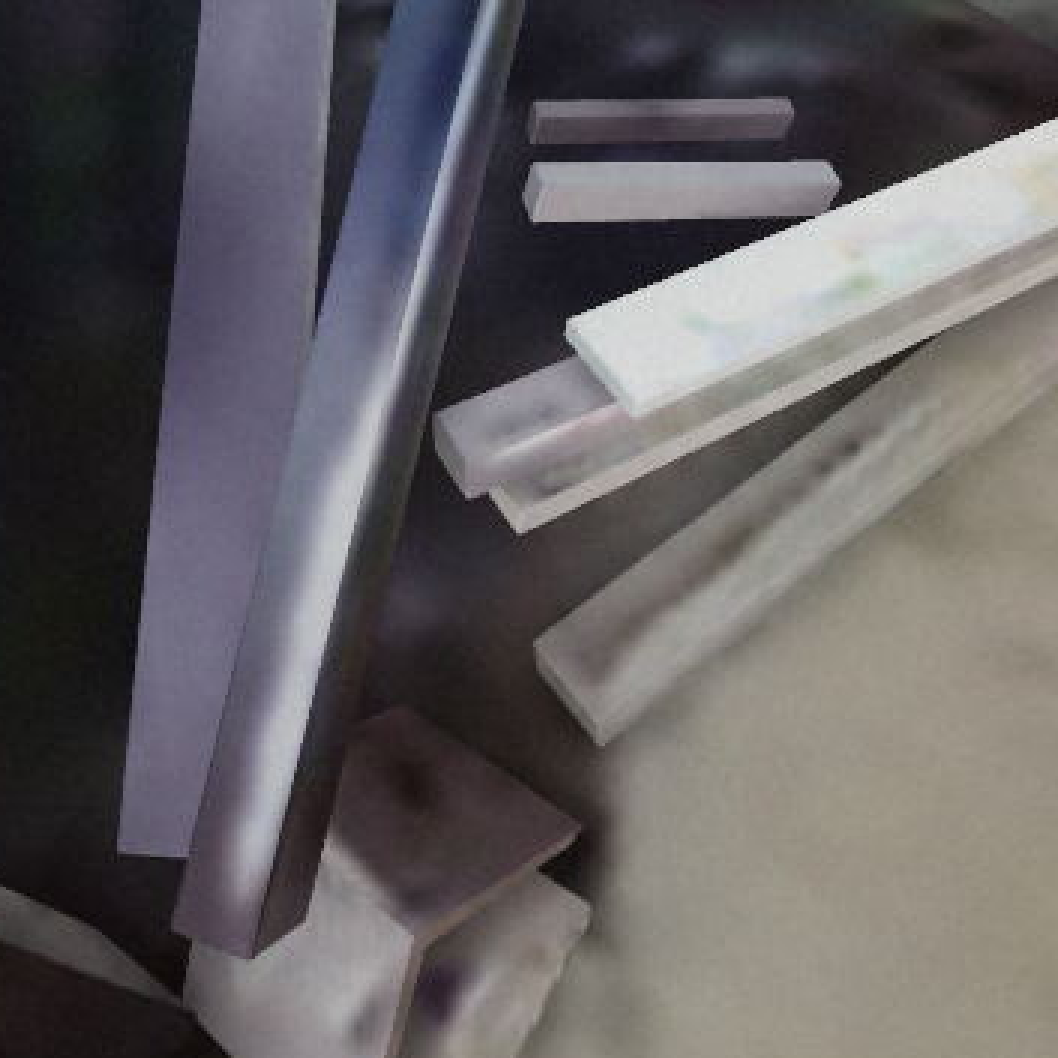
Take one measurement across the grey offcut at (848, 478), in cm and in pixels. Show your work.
Actual size ≈ 2.5 cm
Opposite edges: (810, 431), (881, 520)
Size in the image = √((881 - 810)² + (520 - 431)²) = 114 px
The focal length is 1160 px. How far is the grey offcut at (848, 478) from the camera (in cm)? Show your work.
Distance from the camera = focal length × actual size / size in the image = 1160 × 2.5 / 114 = 25.4 cm
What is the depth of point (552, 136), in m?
0.254
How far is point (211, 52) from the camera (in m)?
0.209
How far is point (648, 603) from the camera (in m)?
0.239
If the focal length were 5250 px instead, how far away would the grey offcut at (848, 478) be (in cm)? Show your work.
Distance from the camera = focal length × actual size / size in the image = 5250 × 2.5 / 114 = 115.1 cm
